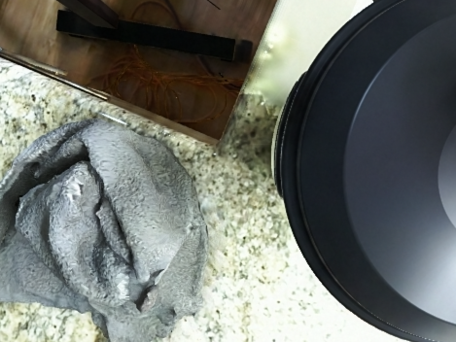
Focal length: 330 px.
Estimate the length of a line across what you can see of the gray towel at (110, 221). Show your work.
Real span ≈ 25.2 cm
Edge pixels: (70, 309), (149, 136)
Span in the image = √((149 - 70)² + (309 - 136)²) = 190 px
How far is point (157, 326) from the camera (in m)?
0.45
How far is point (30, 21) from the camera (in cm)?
124.1
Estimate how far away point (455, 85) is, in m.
0.20
